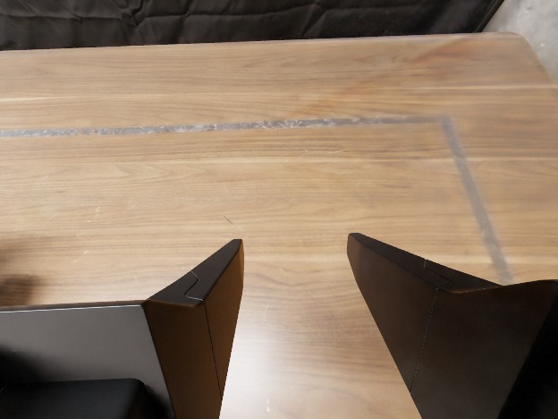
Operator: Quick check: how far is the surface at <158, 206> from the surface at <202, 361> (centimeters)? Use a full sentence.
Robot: distance from the surface at <158, 206> to the surface at <202, 361> is roughly 39.8 cm
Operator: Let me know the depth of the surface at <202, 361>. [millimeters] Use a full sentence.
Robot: Looking through the camera, the surface at <202, 361> is about 58 mm away.
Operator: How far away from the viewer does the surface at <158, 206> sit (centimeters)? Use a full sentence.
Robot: The surface at <158, 206> sits 41.2 cm from the camera.
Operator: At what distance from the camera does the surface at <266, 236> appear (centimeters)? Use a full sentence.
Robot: The distance between the lens and the surface at <266, 236> is 38.7 cm.
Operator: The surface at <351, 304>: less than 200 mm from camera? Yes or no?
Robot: No
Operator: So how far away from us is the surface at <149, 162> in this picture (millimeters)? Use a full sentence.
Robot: The estimated depth of the surface at <149, 162> from the camera is 453 mm.
